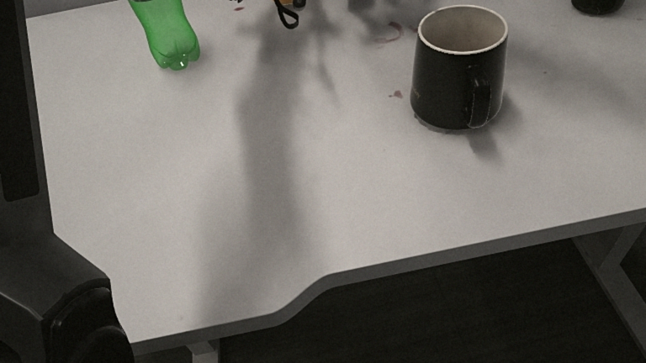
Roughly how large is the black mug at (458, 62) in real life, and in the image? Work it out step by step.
True span ≈ 12.4 cm
Edge pixels: (452, 130), (465, 5)
Span in pixels = √((465 − 452)² + (130 − 5)²) = 126 px
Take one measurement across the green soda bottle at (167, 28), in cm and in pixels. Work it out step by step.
True span ≈ 5.6 cm
Edge pixels: (147, 38), (188, 20)
Span in pixels = √((188 − 147)² + (38 − 20)²) = 45 px
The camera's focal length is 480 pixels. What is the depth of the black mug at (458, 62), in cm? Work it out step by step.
Depth = focal length × true span ÷ span in pixels = 480 × 12.4 ÷ 126 = 47.2 cm
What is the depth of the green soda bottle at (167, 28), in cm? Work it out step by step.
Depth = focal length × true span ÷ span in pixels = 480 × 5.6 ÷ 45 = 59.7 cm
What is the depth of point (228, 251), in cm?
43.2
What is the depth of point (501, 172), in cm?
45.2
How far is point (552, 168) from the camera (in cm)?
44.8
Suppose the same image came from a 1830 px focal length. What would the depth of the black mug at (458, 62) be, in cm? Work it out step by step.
Depth = focal length × true span ÷ span in pixels = 1830 × 12.4 ÷ 126 = 180.1 cm
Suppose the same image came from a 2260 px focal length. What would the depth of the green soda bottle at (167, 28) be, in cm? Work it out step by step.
Depth = focal length × true span ÷ span in pixels = 2260 × 5.6 ÷ 45 = 281.2 cm
